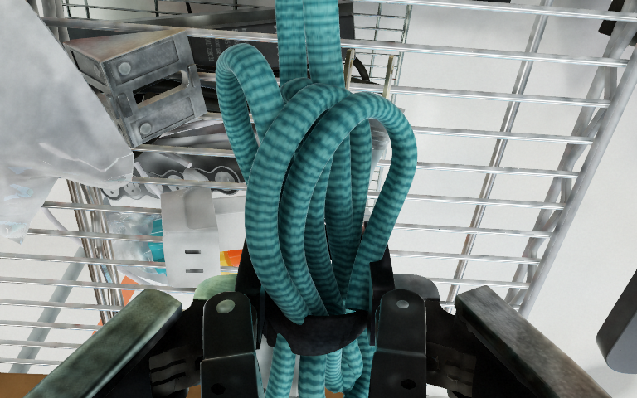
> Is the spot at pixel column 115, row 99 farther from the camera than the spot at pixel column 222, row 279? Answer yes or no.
yes
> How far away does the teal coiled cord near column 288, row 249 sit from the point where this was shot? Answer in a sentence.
I'd say 14.2 cm.
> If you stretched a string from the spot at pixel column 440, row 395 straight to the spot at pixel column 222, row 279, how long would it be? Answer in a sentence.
I'd say 157.1 cm.
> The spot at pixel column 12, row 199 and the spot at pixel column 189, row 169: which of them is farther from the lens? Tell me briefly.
the spot at pixel column 189, row 169
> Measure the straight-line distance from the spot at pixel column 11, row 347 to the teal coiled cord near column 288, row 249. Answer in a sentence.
My estimate is 161.1 cm.
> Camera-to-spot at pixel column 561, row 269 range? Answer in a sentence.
I'd estimate 127.5 cm.
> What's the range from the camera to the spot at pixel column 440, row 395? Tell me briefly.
Maybe 158.0 cm.
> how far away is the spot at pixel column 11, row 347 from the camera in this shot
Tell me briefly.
147.3 cm from the camera.
